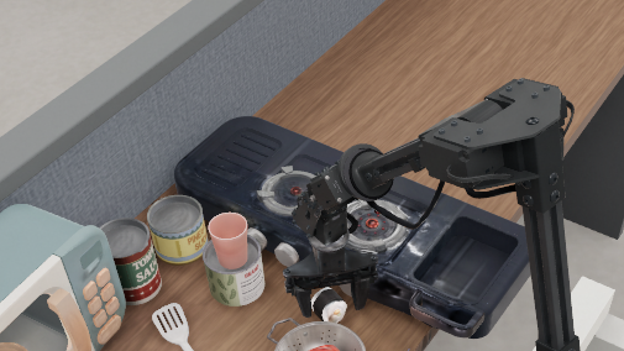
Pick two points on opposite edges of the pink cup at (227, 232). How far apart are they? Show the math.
Actual span ~ 6.2 cm
Edges: (227, 212), (227, 269)
Span in pixels = 269 - 212 = 57 px
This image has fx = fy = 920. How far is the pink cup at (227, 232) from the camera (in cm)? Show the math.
Distance from the camera = focal length * actual span / span in pixels = 920 * 6.2 / 57 = 100.1 cm
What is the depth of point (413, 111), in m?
1.27
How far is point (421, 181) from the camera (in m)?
1.18
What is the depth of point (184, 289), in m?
1.06
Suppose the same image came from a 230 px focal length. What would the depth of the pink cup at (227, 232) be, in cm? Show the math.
Distance from the camera = focal length * actual span / span in pixels = 230 * 6.2 / 57 = 25.0 cm
